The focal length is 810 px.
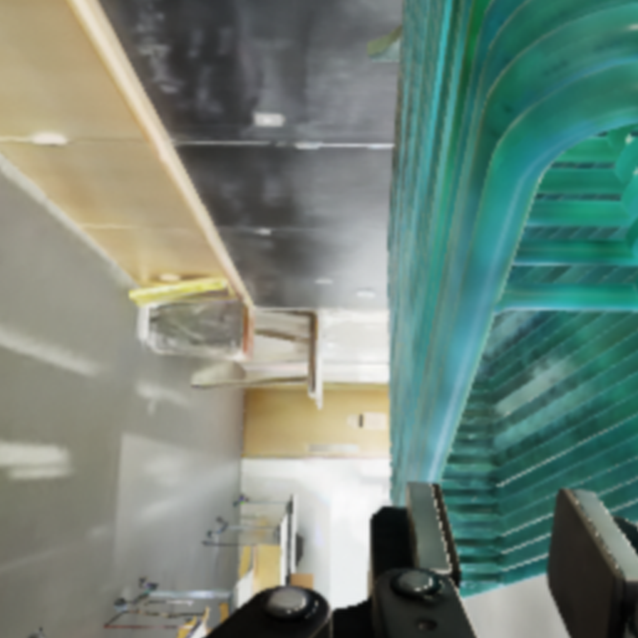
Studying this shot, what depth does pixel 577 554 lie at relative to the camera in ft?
0.461

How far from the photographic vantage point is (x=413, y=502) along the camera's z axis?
14.6 centimetres

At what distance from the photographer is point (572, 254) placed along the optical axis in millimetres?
167

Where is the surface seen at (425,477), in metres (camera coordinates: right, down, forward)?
(0.035, 0.052, 0.260)

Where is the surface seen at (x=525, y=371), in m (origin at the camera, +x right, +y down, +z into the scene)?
(0.113, 0.029, 0.438)

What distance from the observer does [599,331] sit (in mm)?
387

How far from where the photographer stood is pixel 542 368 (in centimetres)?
42.6

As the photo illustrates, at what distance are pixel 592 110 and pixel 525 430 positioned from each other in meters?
0.337

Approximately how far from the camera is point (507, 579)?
41.4cm

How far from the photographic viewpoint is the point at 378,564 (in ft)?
0.431

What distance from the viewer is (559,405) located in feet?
1.319
